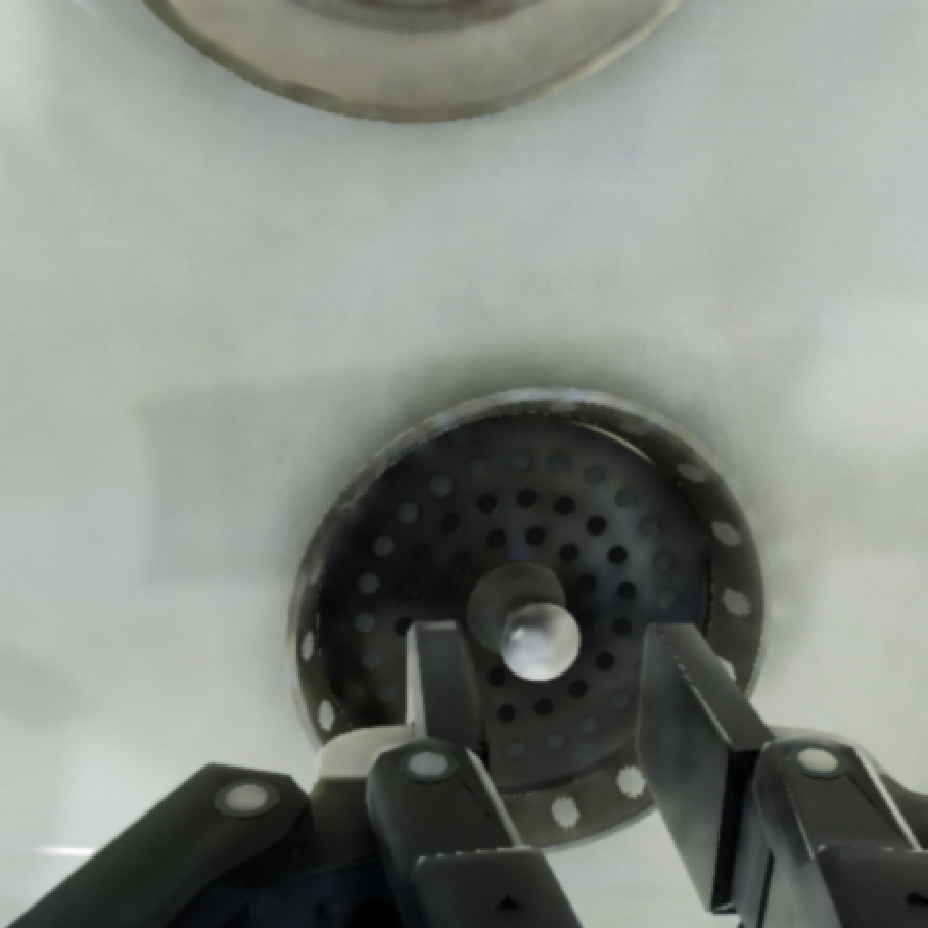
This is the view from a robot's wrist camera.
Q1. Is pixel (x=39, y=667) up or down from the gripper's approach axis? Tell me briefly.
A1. You'd move down.

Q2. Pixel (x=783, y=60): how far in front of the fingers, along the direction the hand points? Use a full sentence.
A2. Along the gripper's pointing direction, pixel (x=783, y=60) lies ahead of the fingertips by 50 mm.

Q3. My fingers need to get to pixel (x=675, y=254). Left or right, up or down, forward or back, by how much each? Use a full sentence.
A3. Your fingertips get to pixel (x=675, y=254) if you move the hand 29 mm right, 53 mm up and 54 mm forward.

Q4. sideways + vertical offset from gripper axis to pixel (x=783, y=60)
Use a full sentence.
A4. The in-plane displacement between the gripper axis and pixel (x=783, y=60) amounts to 43 mm right and 84 mm up.

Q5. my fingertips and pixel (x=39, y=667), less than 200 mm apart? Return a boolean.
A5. True

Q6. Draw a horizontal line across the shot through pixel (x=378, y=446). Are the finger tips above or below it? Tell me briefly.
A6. The finger tips appear below pixel (x=378, y=446) in the shot.

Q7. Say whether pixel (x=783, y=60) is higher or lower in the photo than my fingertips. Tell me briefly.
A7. In the photo, pixel (x=783, y=60) appears higher than the fingertips.

